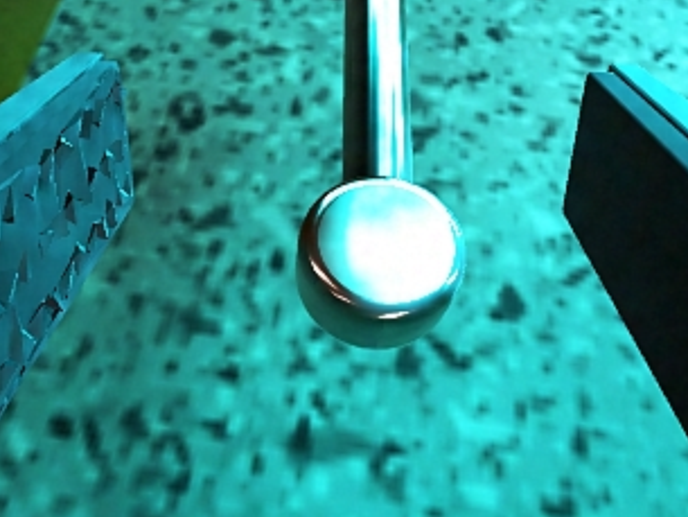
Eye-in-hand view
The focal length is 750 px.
**Question:** Is the spot at 16,242 set back farther from the camera than the ratchet at 391,292?
**Answer:** no

**Question:** Guess how far the spot at 46,355 is from the lens.
**Answer:** about 0.195 m

**Question:** Calculate the distance from the ratchet at 391,292 to the spot at 213,179.
**Answer:** about 0.132 m

